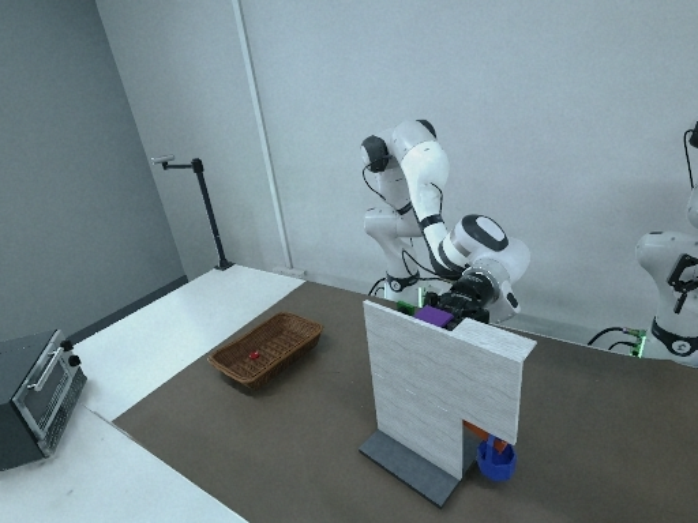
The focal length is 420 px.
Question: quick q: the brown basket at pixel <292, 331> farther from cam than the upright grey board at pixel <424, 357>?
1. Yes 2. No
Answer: 1. Yes

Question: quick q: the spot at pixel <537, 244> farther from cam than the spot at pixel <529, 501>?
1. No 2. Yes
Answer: 2. Yes

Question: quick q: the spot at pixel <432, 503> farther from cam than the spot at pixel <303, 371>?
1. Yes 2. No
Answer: 2. No

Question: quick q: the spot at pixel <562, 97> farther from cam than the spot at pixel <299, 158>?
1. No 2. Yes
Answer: 1. No

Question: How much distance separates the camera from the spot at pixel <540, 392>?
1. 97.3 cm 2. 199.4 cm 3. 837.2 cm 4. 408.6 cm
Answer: 1. 97.3 cm

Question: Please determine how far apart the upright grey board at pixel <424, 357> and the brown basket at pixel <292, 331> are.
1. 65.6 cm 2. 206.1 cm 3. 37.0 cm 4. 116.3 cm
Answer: 1. 65.6 cm

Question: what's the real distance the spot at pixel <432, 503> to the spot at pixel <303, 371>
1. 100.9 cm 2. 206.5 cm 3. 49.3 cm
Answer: 3. 49.3 cm

